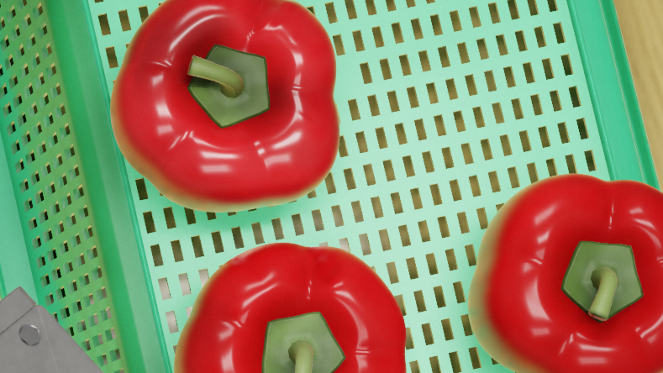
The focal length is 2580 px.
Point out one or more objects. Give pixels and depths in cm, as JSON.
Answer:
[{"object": "red pepper", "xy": [276, 322], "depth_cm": 80.8}, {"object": "green plastic basket", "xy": [594, 35], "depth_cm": 91.5}]

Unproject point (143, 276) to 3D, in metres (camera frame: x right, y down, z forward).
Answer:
(-0.064, 0.031, 0.879)

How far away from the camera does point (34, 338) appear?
0.590m

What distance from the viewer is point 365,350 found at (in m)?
0.811

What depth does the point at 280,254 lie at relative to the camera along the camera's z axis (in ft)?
2.659

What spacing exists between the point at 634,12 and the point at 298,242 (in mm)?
210

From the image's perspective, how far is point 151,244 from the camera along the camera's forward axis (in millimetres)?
881

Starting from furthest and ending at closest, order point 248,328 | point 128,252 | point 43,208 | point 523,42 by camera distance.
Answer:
point 523,42
point 43,208
point 128,252
point 248,328

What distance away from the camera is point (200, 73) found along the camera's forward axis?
80.2 cm

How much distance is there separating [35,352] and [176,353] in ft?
0.767

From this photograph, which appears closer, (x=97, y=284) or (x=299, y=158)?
(x=299, y=158)

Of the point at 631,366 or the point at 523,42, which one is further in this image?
the point at 523,42

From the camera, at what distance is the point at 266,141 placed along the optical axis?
2.670 ft

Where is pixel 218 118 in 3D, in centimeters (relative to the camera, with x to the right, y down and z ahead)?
(-3.6, -2.2, 81.6)

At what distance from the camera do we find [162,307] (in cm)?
87.9

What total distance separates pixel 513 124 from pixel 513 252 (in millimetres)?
94

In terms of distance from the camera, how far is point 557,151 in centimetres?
90.7

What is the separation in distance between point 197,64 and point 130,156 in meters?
0.045
